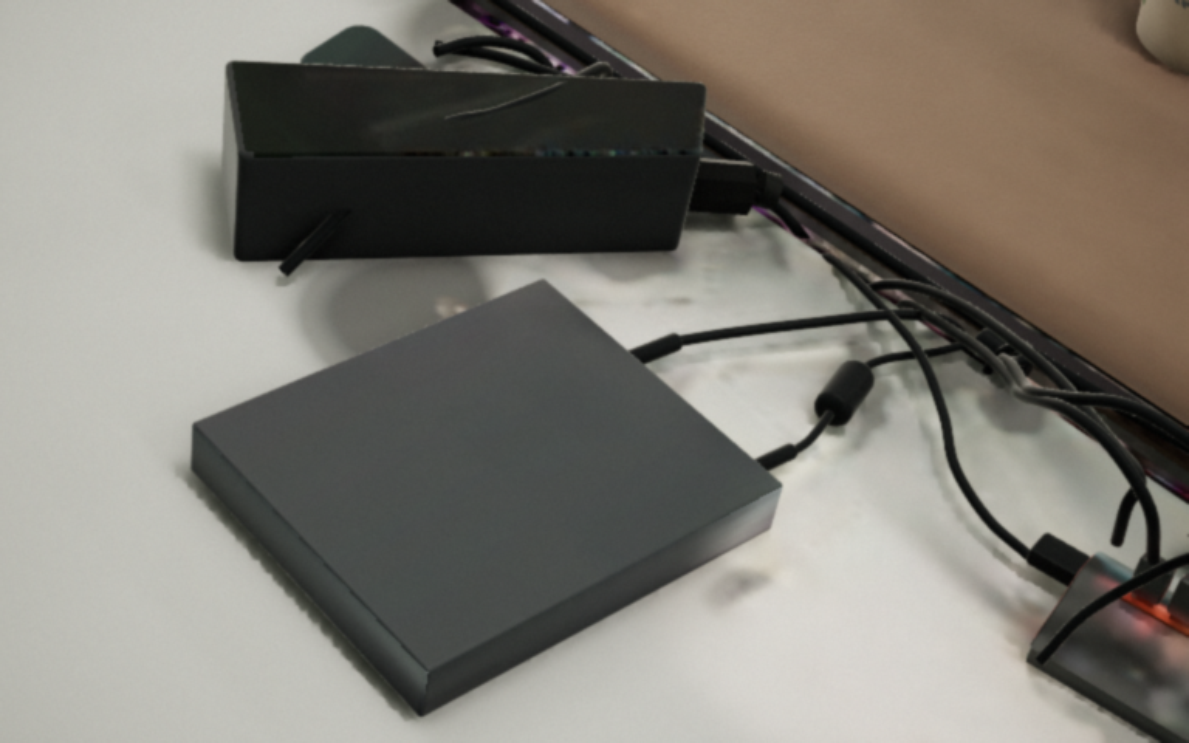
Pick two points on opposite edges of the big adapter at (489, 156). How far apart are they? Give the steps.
Real span ~ 8.1 cm
Edges: (489, 73), (489, 255)
Apparent span = 255 - 73 = 182 px
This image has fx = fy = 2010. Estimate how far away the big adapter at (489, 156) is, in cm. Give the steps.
Depth = focal length * real span / apparent span = 2010 * 8.1 / 182 = 89.5 cm
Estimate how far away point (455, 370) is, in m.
0.768
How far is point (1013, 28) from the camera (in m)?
1.089
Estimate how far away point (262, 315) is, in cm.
81.4
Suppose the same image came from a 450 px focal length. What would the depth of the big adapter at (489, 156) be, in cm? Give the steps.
Depth = focal length * real span / apparent span = 450 * 8.1 / 182 = 20.0 cm
